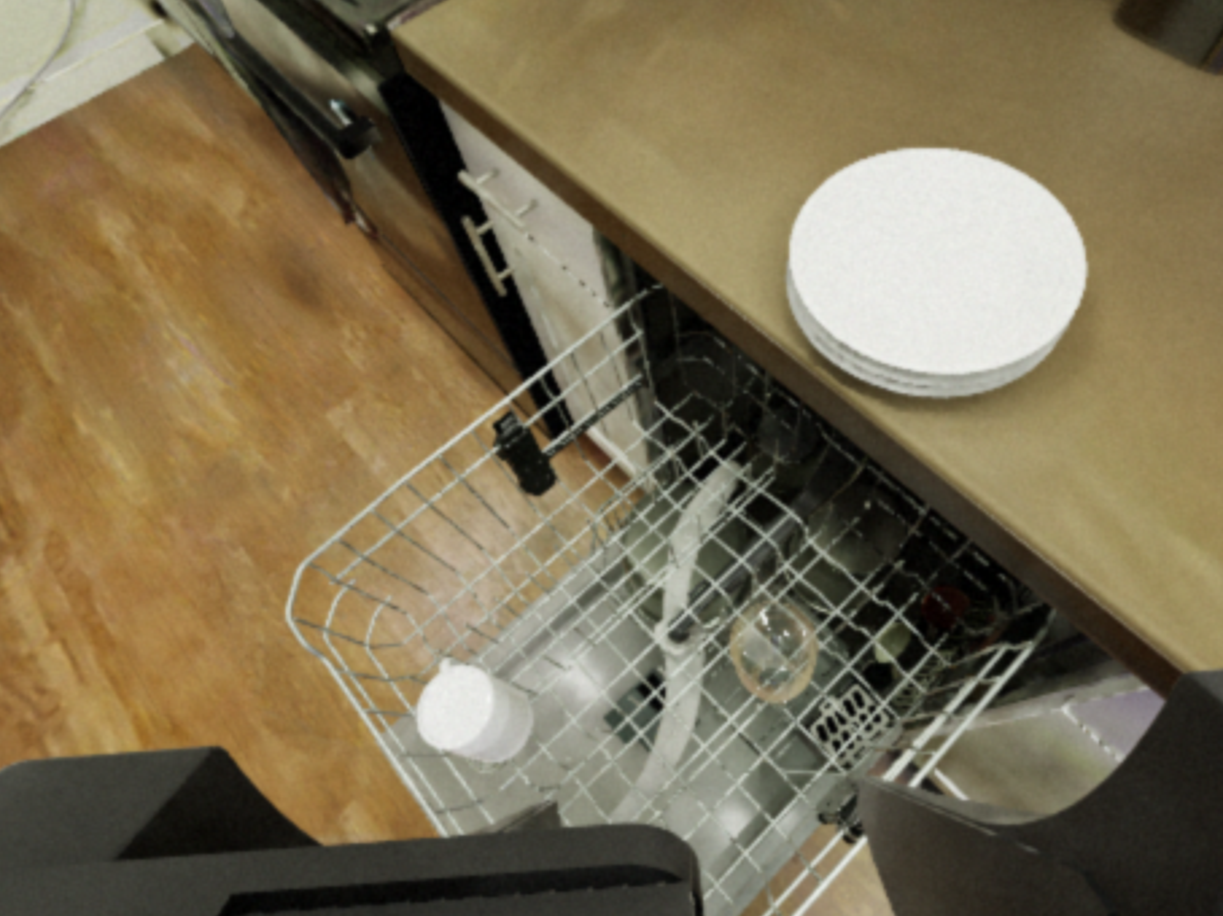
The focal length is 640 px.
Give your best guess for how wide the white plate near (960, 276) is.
20.3 centimetres
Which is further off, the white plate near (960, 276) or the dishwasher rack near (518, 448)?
The dishwasher rack
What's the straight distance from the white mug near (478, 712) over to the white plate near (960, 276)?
54.9 centimetres
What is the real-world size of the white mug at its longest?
11.7 centimetres
